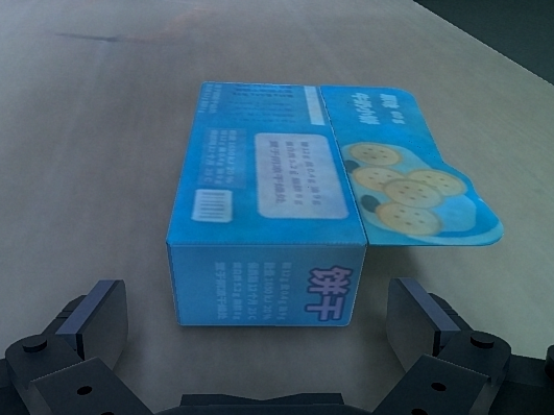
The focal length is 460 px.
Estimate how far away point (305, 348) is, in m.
0.15
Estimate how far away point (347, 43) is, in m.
0.40
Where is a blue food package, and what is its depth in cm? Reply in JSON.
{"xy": [249, 160], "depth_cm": 16.9}
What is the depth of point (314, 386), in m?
0.14
